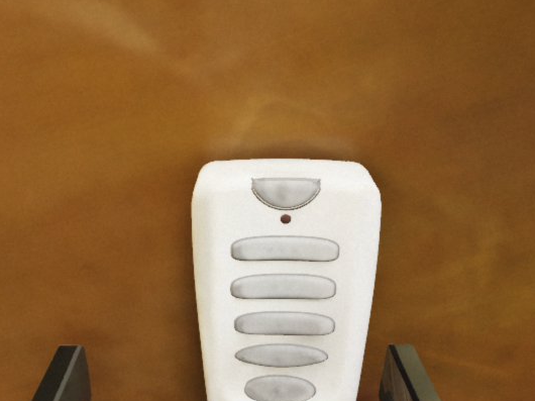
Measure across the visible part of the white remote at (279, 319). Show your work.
Physical size ≈ 4.6 cm
Opposite edges: (197, 319), (369, 319)
Apparent size = 369 − 197 = 172 px
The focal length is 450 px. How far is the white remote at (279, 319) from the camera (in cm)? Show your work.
Distance = focal length × physical size ÷ apparent size = 450 × 4.6 ÷ 172 = 12.0 cm
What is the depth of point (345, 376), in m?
0.128
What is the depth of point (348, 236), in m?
0.116
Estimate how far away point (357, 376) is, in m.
0.129
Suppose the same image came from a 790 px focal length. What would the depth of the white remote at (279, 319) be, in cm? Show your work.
Distance = focal length × physical size ÷ apparent size = 790 × 4.6 ÷ 172 = 21.1 cm
